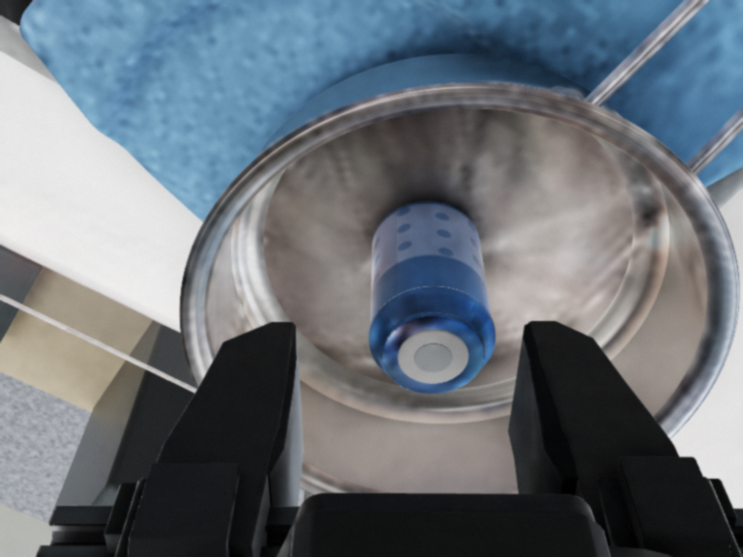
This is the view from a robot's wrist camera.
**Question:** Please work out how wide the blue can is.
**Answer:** About 2.1 cm.

